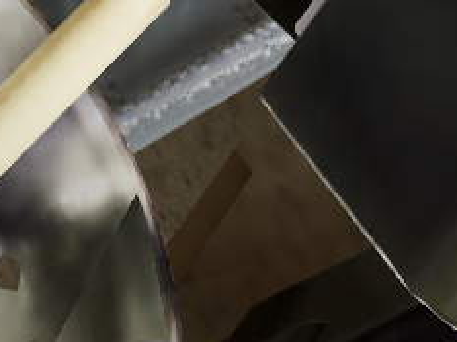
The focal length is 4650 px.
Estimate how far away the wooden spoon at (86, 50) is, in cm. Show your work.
Real size ≈ 1.0 cm
Endpoints: (59, 25), (105, 68)
Apparent size = √((105 - 59)² + (68 - 25)²) = 63 px
Distance = focal length × real size / apparent size = 4650 × 1.0 / 63 = 73.8 cm
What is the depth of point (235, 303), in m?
1.142
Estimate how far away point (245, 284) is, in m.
1.138
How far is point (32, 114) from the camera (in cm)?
74.0
